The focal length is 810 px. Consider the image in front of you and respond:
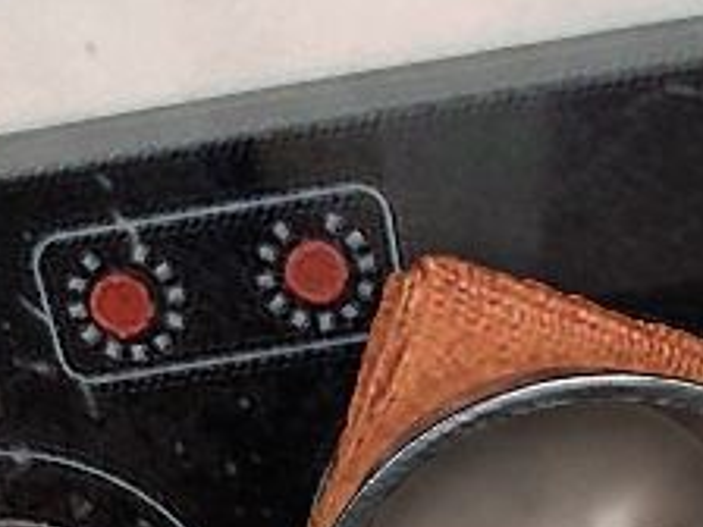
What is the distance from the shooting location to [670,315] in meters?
0.154

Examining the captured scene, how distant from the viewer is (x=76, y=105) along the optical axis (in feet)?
0.506

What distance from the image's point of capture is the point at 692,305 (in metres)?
0.154

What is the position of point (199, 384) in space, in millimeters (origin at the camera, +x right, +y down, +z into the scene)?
(-29, 24, 157)

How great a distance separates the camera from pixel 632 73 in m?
0.148

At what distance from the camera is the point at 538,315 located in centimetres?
15.0

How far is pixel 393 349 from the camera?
0.492 ft

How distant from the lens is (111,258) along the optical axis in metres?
0.153

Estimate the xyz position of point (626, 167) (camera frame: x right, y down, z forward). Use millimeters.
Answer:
(50, -17, 150)

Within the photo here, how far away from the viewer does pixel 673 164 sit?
0.150m

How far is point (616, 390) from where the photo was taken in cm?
12.1

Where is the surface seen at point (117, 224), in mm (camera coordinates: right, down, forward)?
(-43, -6, 153)
